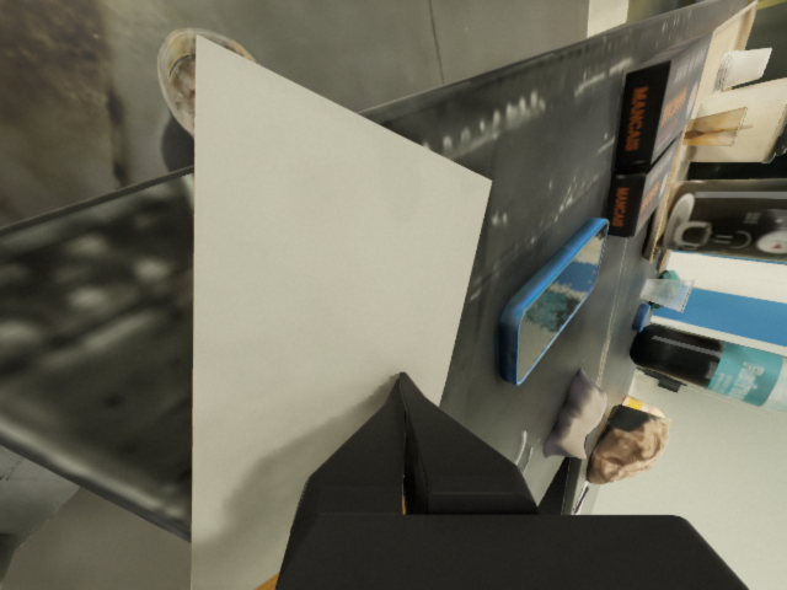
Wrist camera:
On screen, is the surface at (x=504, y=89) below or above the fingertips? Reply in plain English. In the photo, the surface at (x=504, y=89) is above the fingertips.
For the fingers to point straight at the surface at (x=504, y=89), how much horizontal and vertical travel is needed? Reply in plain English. In the plane at right angles to the fingers, the tool must move to align with the surface at (x=504, y=89) by 4.6 centimetres right and 12.8 centimetres up.
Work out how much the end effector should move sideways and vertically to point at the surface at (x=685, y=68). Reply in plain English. Before approaching the surface at (x=685, y=68), the arm must first move 22.7 centimetres right and 17.6 centimetres up.
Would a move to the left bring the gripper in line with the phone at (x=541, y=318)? no
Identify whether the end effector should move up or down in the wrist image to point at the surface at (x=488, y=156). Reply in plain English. Going by the hand-eye camera, the hand must shift toward the surface at (x=488, y=156) up.
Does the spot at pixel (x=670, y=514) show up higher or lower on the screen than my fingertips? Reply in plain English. The spot at pixel (x=670, y=514) is lower in the image.
